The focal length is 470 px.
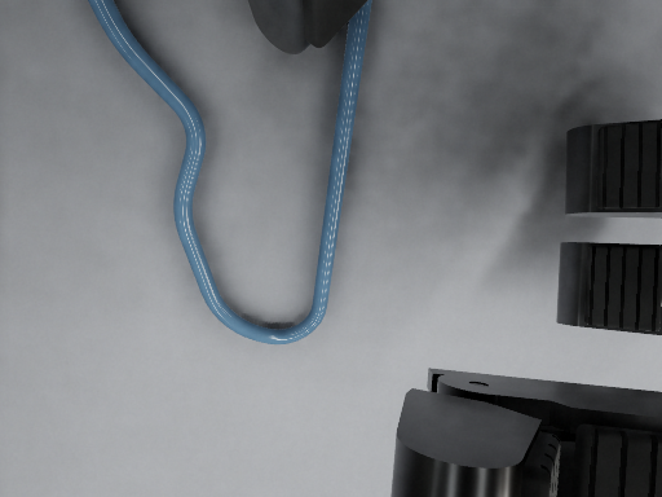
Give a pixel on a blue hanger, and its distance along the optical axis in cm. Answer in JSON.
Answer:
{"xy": [334, 202], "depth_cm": 12.4}

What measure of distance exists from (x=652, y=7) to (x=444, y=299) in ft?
0.321

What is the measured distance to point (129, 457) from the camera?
0.515 feet

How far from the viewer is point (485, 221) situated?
14.4 cm

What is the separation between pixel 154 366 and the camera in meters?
0.142

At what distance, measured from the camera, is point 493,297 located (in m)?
0.159

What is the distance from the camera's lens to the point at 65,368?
136 mm

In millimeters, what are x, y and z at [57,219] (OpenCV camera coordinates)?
(-67, -7, 116)

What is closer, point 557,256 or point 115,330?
point 115,330

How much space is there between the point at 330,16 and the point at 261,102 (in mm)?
32

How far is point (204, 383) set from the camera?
150mm

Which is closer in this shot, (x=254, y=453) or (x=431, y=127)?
(x=431, y=127)

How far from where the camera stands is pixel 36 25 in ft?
0.318

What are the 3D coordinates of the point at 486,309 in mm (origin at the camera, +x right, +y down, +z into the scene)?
(53, 21, 161)

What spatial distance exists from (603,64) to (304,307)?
108 millimetres

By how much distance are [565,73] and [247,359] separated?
0.404ft

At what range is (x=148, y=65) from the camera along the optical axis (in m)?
0.100

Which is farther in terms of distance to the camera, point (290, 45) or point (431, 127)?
point (431, 127)
